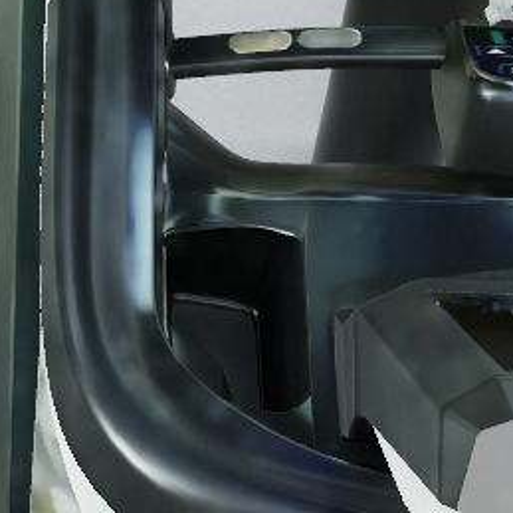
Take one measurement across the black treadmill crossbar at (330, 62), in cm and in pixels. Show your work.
Real size ≈ 21.9 cm
Opposite edges: (164, 62), (443, 62)
Apparent size = 443 − 164 = 279 px
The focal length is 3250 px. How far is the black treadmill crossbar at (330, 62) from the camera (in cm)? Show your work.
Depth = focal length × real size ÷ apparent size = 3250 × 21.9 ÷ 279 = 255.1 cm
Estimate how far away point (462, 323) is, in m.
2.049
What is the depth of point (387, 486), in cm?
226.6
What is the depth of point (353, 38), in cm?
255.1
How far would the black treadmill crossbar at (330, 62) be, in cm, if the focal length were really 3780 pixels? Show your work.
Depth = focal length × real size ÷ apparent size = 3780 × 21.9 ÷ 279 = 296.7 cm
